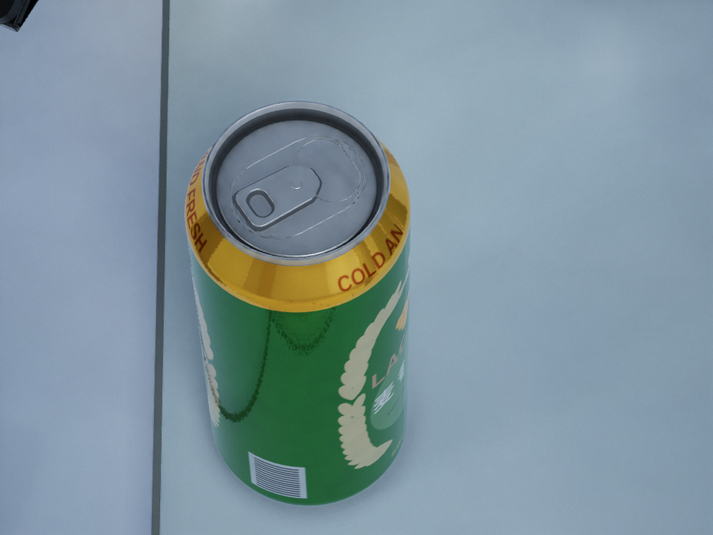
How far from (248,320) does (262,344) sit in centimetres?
1.3

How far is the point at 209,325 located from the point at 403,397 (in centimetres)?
8.8

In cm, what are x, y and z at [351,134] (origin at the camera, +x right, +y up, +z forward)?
(-0.1, 3.9, 80.2)

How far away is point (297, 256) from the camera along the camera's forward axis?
781 mm

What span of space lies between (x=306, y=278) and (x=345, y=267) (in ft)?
0.039

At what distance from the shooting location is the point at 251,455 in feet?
2.904

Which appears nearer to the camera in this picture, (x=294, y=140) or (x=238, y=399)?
(x=294, y=140)

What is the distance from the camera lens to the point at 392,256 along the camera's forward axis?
0.792m

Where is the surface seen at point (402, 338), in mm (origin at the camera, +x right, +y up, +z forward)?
(14, -22, 849)

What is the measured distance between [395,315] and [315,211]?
5.4cm

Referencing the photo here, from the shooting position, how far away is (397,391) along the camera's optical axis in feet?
2.866

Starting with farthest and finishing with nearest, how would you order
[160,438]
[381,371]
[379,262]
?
[160,438] → [381,371] → [379,262]

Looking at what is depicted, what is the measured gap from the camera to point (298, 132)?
0.801 m

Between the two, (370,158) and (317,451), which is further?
(317,451)

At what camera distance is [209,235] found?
0.788 metres

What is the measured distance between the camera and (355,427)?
0.864m

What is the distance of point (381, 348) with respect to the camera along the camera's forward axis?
831mm

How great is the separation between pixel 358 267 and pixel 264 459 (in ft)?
0.392

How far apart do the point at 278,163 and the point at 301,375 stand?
0.069 meters

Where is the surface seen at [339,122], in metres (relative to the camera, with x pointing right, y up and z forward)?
(-0.005, 0.042, 0.802)

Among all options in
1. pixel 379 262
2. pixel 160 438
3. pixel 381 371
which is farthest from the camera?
pixel 160 438

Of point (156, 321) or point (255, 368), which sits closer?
point (255, 368)

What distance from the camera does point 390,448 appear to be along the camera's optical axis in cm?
90.0
